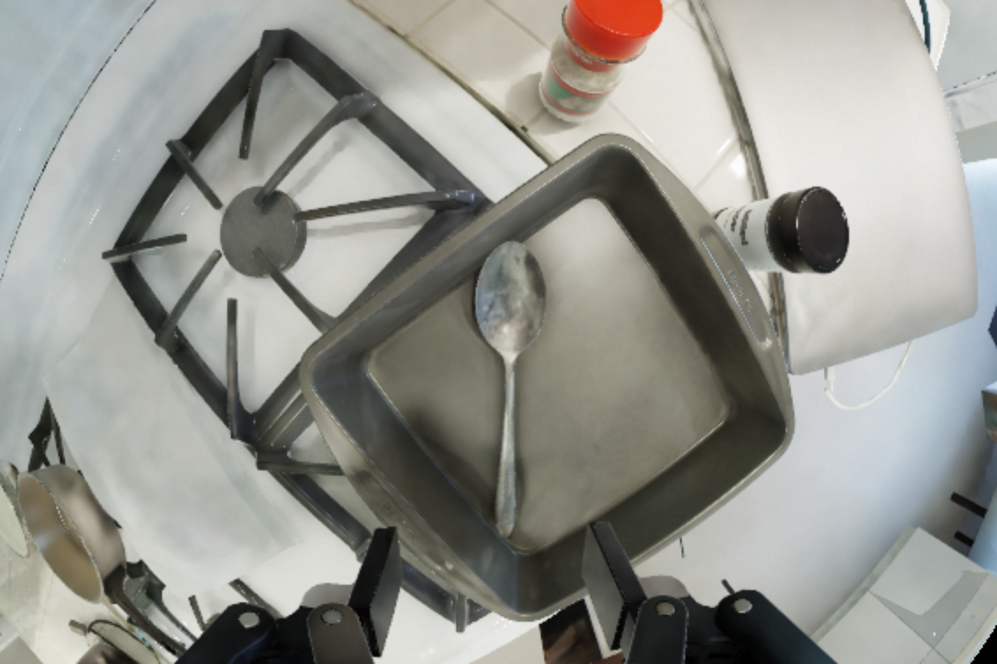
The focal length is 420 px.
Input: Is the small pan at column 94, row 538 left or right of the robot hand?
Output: left
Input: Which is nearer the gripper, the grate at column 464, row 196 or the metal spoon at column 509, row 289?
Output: metal spoon
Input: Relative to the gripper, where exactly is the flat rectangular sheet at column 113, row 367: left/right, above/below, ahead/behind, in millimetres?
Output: left: 351, then up: 1, then forward: 174
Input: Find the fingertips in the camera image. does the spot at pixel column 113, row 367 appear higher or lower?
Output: higher
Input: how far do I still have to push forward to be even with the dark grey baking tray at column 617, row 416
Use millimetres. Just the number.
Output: 126
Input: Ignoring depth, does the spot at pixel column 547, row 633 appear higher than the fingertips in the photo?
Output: no
